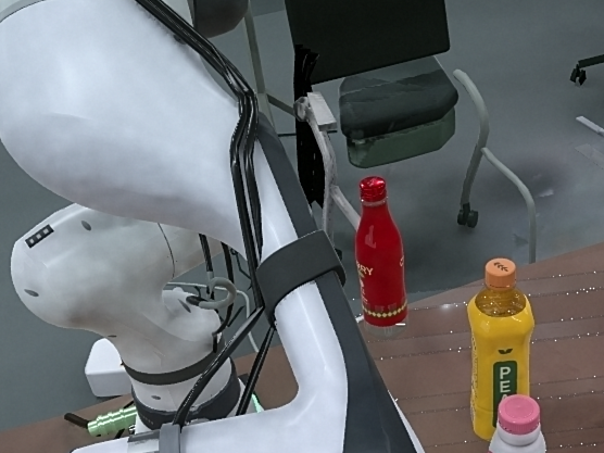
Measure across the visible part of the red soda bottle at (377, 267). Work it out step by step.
Actual size ≈ 4.9 cm
Endpoints: (357, 269), (403, 265)
Apparent size = sqrt((403 - 357)^2 + (269 - 265)^2) = 46 px
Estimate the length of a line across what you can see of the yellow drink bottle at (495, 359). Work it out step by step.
Actual size ≈ 5.8 cm
Endpoints: (472, 360), (528, 358)
Apparent size = sqrt((528 - 472)^2 + (360 - 358)^2) = 56 px
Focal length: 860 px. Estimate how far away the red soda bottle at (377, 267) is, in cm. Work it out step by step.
Depth = focal length * actual size / apparent size = 860 * 4.9 / 46 = 91.6 cm
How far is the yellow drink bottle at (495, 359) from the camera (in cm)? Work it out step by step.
Depth = focal length * actual size / apparent size = 860 * 5.8 / 56 = 89.1 cm
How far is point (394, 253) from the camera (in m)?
0.89
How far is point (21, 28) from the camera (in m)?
0.41
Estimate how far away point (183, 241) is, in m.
0.83
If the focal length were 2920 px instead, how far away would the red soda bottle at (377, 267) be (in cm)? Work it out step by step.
Depth = focal length * actual size / apparent size = 2920 * 4.9 / 46 = 311.0 cm
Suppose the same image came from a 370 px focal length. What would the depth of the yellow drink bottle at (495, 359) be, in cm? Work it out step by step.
Depth = focal length * actual size / apparent size = 370 * 5.8 / 56 = 38.3 cm
